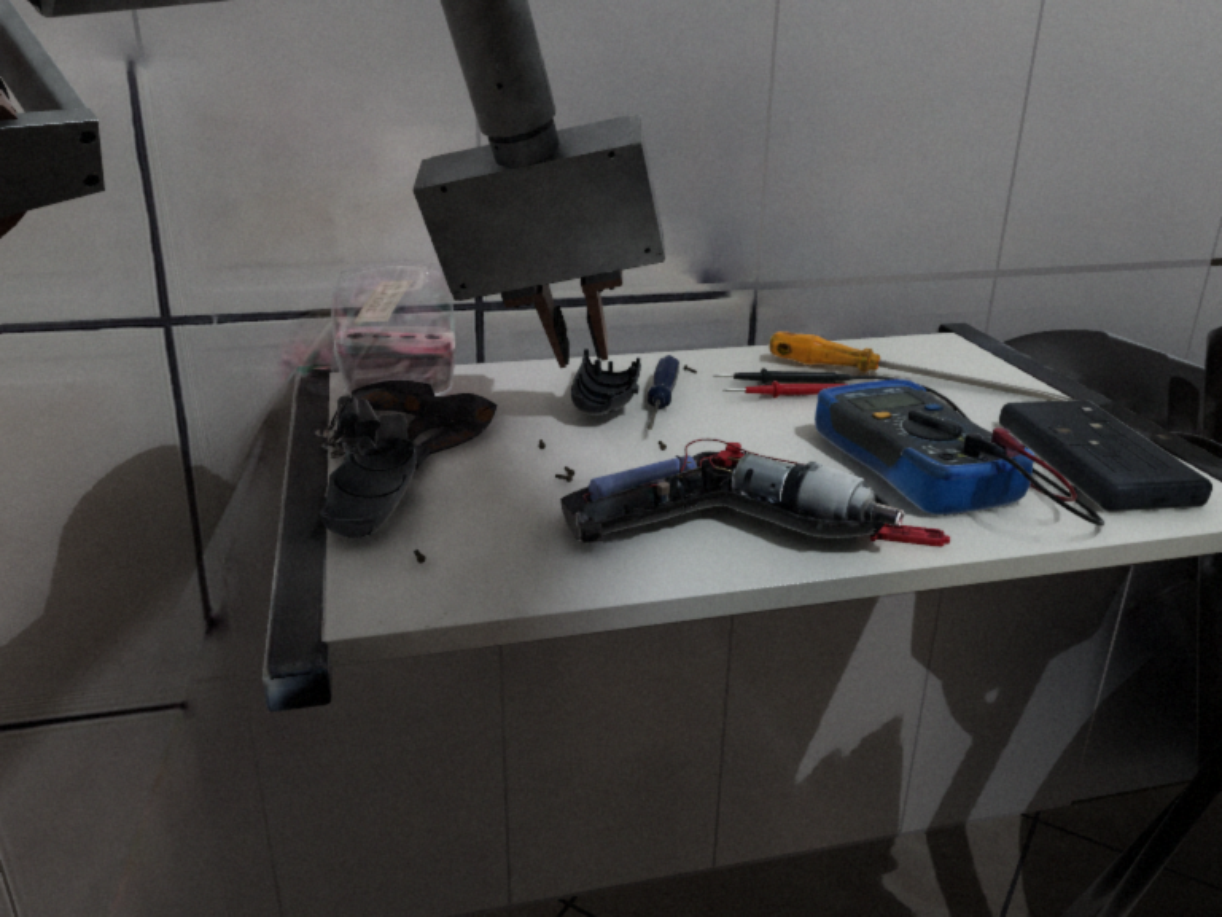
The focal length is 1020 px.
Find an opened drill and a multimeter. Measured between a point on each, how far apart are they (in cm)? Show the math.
Opened drill: pixel (602, 507), depth ≈ 57.2 cm
Multimeter: pixel (958, 449), depth ≈ 62.2 cm
Difference in the image plane ≈ 21.9 cm
Depth difference = 62.2 − 57.2 = 5.0 cm
Straight-line distance = √(difference in the image plane² + depth difference²) = √(21.9² + 5.0²) = 22.5 cm
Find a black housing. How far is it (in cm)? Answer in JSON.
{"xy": [600, 384], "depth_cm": 79.7}
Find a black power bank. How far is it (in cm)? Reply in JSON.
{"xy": [1122, 483], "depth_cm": 61.3}
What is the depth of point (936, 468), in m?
0.595
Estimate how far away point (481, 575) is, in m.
0.541
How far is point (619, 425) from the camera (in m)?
0.731
